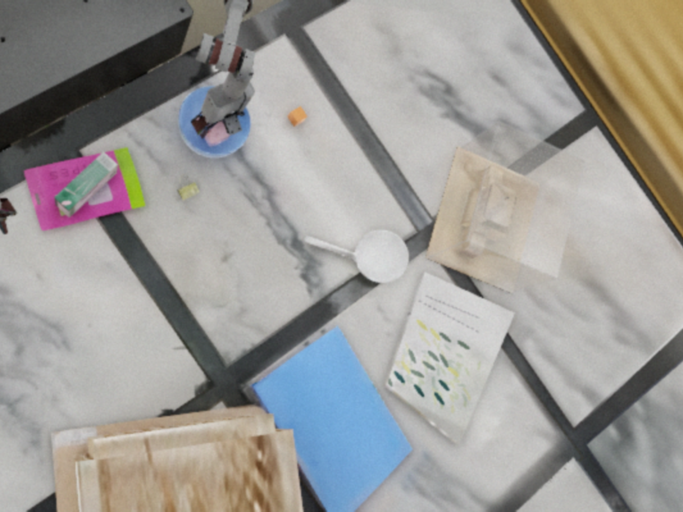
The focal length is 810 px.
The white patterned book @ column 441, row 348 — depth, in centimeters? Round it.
177 cm
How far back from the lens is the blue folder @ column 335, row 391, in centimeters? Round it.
168 cm
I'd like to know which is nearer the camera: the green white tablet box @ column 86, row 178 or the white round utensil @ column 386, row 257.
the green white tablet box
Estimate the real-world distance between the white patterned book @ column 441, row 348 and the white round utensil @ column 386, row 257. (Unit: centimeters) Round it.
23 cm
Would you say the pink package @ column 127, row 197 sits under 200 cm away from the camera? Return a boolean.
true
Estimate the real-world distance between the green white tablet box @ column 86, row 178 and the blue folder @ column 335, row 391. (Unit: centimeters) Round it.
65 cm
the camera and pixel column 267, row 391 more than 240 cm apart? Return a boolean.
false
